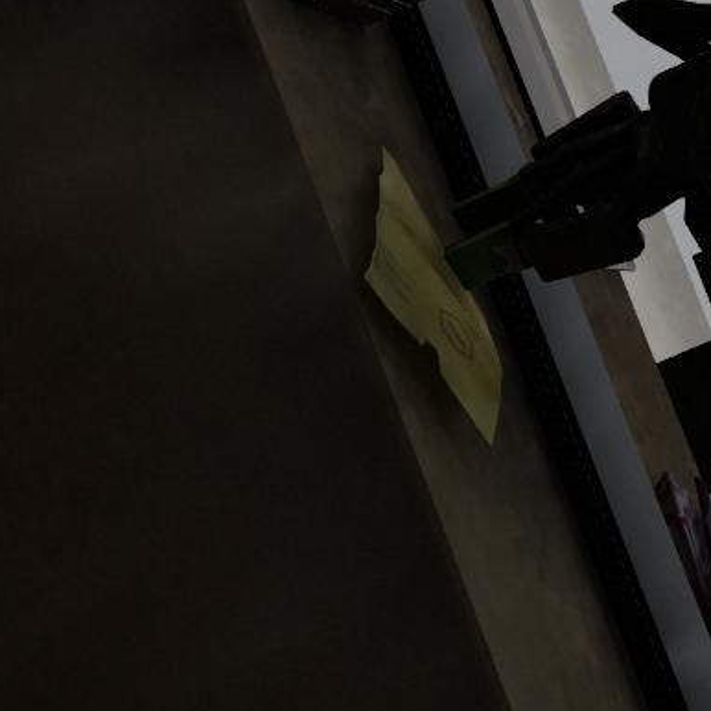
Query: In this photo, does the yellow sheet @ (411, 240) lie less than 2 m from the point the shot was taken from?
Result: yes
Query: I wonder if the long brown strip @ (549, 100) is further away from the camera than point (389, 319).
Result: yes
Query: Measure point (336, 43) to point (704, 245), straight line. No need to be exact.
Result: 0.2 m
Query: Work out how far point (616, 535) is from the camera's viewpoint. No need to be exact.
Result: 1.5 m
